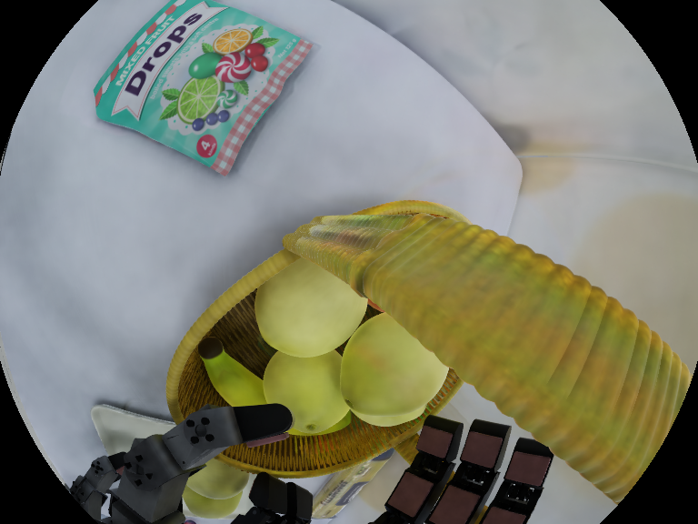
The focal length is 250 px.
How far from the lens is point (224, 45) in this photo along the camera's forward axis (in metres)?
0.114

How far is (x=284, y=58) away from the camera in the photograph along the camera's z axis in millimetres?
143

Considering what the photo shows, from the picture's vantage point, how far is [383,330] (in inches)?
5.78

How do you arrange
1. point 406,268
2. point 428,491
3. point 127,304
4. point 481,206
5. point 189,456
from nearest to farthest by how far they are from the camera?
point 406,268, point 189,456, point 428,491, point 127,304, point 481,206

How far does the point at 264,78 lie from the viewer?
139mm

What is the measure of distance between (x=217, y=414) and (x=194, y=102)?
0.186 m

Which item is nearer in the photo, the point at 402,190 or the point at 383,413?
the point at 383,413

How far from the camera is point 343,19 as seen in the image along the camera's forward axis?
6.24 inches

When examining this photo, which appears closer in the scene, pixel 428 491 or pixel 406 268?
pixel 406 268

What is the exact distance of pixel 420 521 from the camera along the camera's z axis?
0.101m

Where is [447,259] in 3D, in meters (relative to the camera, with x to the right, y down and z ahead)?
(0.014, 0.000, 0.033)

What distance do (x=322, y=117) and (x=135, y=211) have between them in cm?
16.9

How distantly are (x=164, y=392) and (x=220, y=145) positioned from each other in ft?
0.773

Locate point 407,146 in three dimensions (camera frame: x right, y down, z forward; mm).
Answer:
(56, -111, 217)

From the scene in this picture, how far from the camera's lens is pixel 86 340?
0.135 m

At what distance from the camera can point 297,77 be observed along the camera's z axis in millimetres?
164

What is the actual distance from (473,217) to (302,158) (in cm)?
20.9
